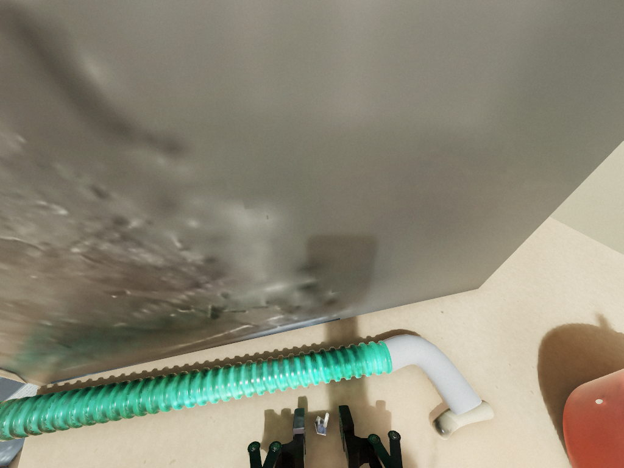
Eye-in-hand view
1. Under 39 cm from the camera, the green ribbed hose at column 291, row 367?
yes
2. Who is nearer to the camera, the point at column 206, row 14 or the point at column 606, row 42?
the point at column 206, row 14
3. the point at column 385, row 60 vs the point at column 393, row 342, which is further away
the point at column 393, row 342
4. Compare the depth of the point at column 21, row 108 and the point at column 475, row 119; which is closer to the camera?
the point at column 21, row 108
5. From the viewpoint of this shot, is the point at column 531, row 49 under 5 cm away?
no
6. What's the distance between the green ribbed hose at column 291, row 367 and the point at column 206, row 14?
19.8 cm
